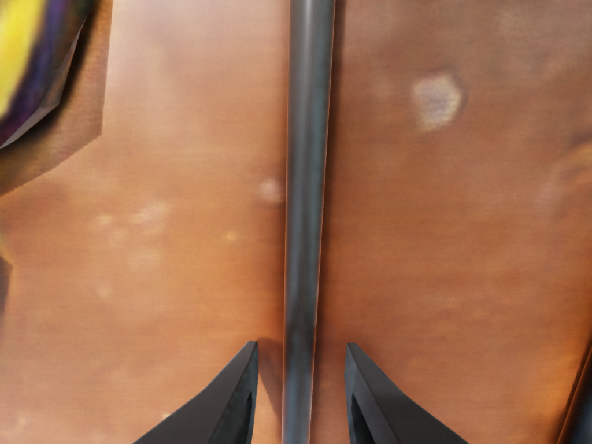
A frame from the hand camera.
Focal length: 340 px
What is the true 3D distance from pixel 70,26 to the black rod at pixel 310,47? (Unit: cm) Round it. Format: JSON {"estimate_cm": 5}
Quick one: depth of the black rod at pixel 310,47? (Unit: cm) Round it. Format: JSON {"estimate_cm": 7}
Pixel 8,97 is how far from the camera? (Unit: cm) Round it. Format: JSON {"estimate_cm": 8}
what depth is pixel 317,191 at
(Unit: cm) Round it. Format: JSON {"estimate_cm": 8}
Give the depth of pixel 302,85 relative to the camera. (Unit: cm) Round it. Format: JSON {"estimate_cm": 8}
